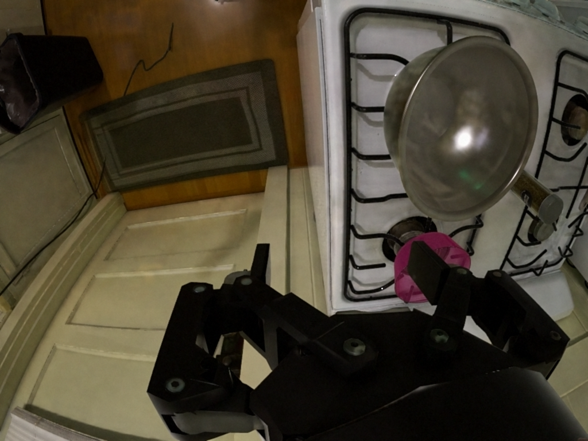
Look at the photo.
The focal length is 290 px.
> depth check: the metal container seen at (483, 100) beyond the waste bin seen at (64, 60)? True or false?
False.
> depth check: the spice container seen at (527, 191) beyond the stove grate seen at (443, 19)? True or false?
True.
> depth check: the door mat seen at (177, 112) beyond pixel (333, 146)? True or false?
True.
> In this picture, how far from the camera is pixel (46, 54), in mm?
660 mm.
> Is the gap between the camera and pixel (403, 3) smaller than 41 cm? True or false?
True.
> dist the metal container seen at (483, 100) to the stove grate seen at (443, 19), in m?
0.102 m.
